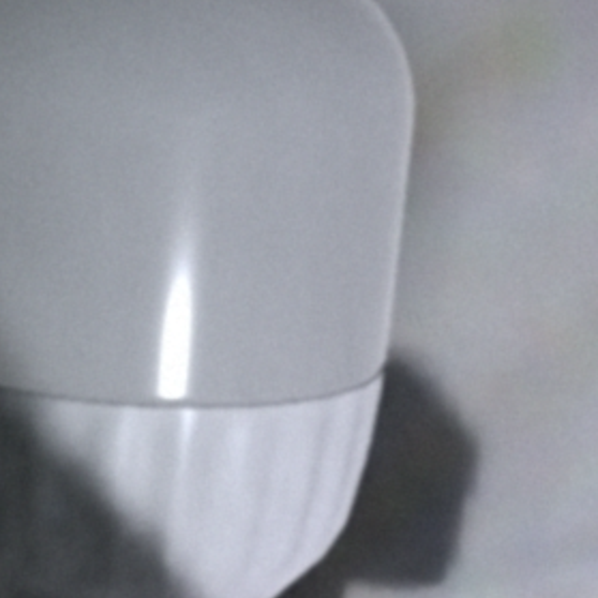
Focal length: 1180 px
the point at <123, 485> range from camera: 101 mm.
estimated 3D distance, the point at <123, 485> to the point at <326, 590>: 91 mm.
camera depth of the point at <414, 356>: 164 mm.
range the point at <414, 356> to the point at <174, 26>: 79 mm.
range the point at <573, 564> to the point at <588, 551>: 3 mm.
